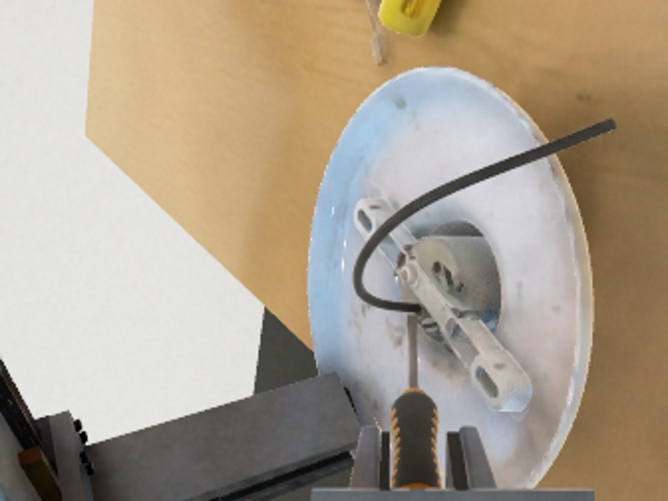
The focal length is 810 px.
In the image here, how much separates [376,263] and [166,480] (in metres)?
0.103

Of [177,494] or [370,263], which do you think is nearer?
[177,494]

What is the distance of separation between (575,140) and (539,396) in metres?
0.074

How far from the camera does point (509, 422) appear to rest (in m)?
0.236

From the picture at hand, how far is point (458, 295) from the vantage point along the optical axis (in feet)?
0.829

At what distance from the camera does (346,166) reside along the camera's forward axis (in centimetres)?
30.4

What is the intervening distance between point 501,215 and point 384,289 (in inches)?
2.71

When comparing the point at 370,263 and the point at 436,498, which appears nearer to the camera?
the point at 436,498

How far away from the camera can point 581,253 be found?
198mm

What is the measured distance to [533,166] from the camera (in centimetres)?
22.4

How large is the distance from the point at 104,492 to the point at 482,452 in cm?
14.5

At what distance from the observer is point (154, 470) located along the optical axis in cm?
27.4

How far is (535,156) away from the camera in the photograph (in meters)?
0.196

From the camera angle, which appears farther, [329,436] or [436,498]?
[329,436]

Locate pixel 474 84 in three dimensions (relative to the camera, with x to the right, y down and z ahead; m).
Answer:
(0.042, -0.050, 0.239)

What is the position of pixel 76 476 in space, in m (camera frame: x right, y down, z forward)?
(-0.077, 0.068, 0.252)

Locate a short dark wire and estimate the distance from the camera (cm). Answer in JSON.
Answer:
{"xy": [587, 134], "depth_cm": 19.5}

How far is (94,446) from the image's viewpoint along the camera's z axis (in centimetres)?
27.9
